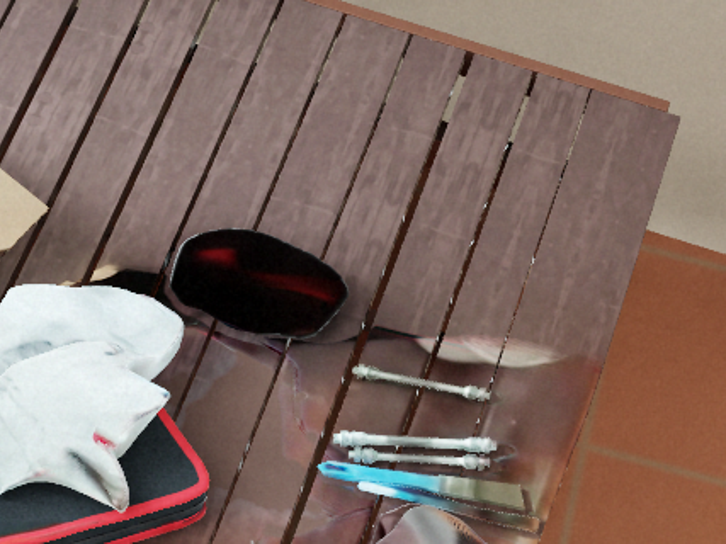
- the white rag @ 48,354 range from camera: 235 cm
- the thin white rod @ 461,444 depth: 251 cm
- camera range to the blue paint brush @ 471,492: 249 cm
- point 606,320 camera distance: 263 cm
- measured depth of point 356,19: 281 cm
- distance camera to point 249,33: 279 cm
- point 369,50 z-depth: 279 cm
